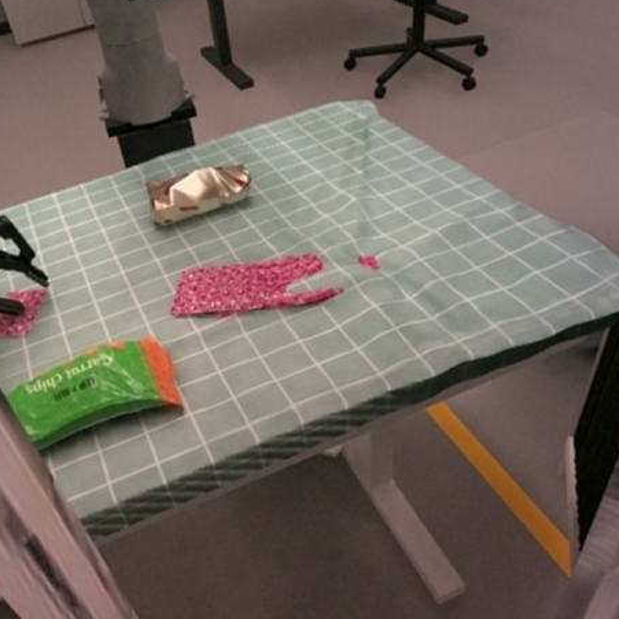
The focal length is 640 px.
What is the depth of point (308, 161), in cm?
100.4
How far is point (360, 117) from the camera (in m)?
1.091
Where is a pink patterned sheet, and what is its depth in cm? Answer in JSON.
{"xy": [275, 280], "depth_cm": 78.1}
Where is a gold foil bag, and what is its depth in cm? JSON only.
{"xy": [181, 196], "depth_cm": 90.0}
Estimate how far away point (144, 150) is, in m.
1.204
